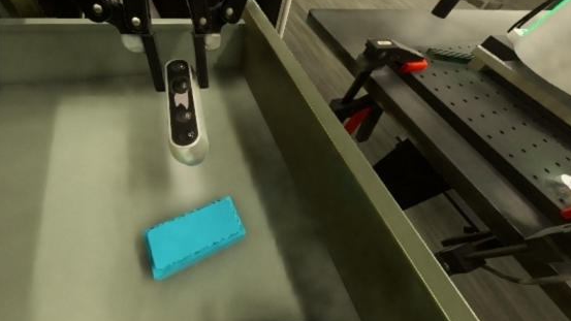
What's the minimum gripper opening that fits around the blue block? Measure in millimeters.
35
